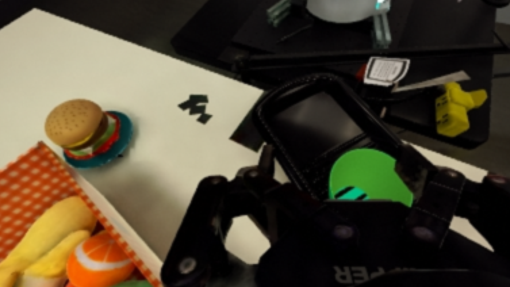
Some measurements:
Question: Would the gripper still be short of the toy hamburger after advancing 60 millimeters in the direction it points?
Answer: yes

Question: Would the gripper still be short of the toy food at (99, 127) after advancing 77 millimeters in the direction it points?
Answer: yes

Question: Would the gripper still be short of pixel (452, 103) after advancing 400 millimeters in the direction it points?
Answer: no

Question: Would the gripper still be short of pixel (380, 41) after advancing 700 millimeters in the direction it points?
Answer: no

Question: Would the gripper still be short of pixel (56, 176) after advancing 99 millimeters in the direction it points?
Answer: no

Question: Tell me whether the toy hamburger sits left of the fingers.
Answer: yes

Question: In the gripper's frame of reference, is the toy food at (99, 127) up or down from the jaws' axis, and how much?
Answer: It's 33 millimeters down.

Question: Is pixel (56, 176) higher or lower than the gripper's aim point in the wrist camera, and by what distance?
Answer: Target offset 64 millimeters down.

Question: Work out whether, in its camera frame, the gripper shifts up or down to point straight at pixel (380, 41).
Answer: Up, in the image.

